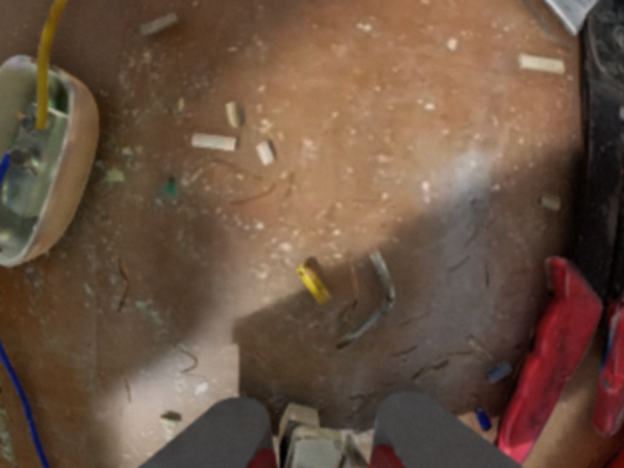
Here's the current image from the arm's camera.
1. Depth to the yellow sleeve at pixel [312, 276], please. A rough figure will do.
11 centimetres
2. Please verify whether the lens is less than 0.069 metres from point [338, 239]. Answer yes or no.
No
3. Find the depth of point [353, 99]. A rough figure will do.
11 centimetres
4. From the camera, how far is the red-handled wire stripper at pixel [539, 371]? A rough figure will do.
11 centimetres
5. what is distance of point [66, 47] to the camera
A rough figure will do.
10 centimetres
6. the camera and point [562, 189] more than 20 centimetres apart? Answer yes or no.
No
